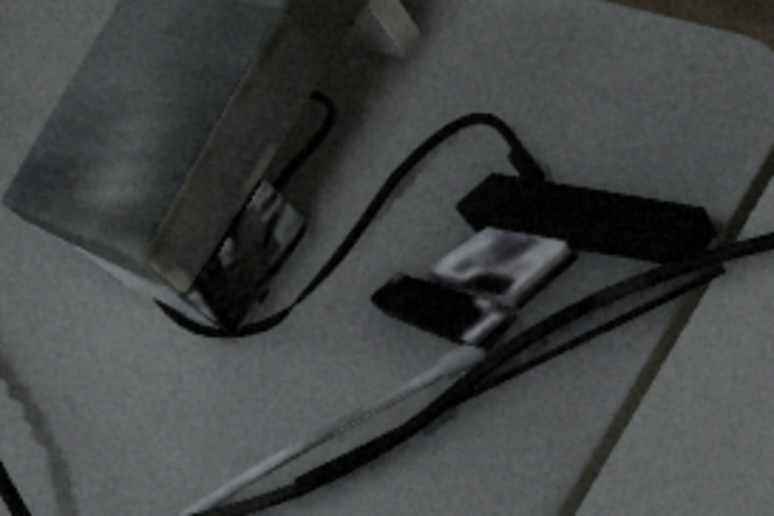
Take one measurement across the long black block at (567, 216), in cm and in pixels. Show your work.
Physical size ≈ 9.8 cm
Opposite edges: (462, 199), (713, 240)
Apparent size = √((713 − 462)² + (240 − 199)²) = 254 px
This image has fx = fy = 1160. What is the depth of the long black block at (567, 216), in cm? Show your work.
Distance from the camera = focal length × physical size / apparent size = 1160 × 9.8 / 254 = 44.8 cm
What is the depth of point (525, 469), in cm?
41.0
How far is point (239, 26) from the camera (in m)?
0.457
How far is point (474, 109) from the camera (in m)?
0.487
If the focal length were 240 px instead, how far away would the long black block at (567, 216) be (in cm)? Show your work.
Distance from the camera = focal length × physical size / apparent size = 240 × 9.8 / 254 = 9.3 cm
